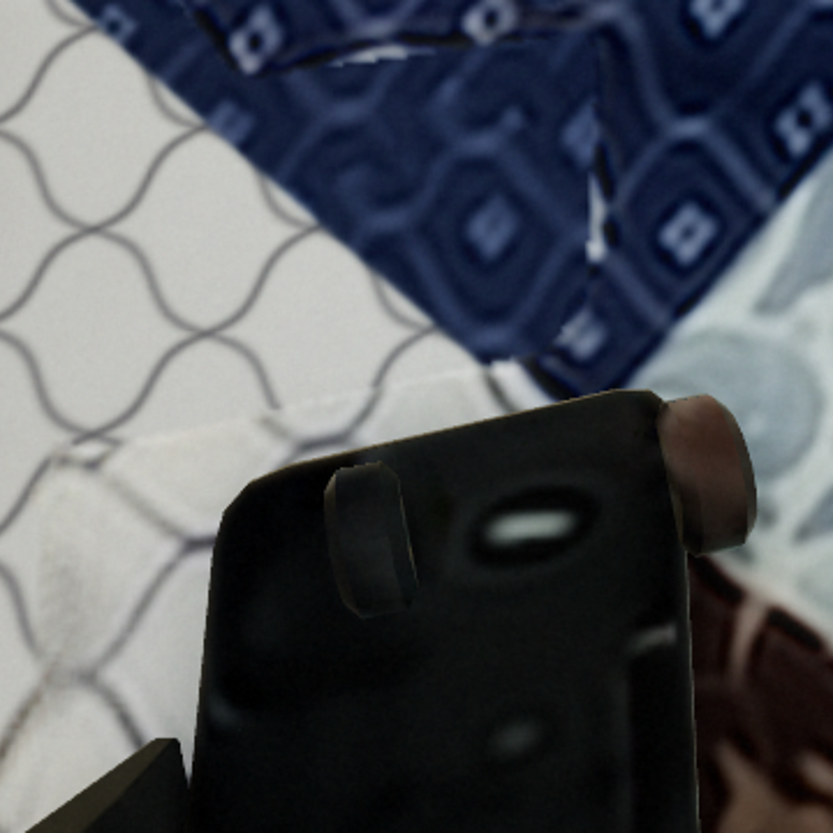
Determine the left-right offset of pixel (568,561) from the fingertips.
right 0.6 cm
Across and up/down, how far is pixel (510,496) from where the TCP is pointing?
A) left 0.1 cm / up 3.3 cm
B) left 0.1 cm / down 3.3 cm
A)
Gripper-frame vertical error to pixel (568,561)?
A) down 2.6 cm
B) up 2.6 cm
B)
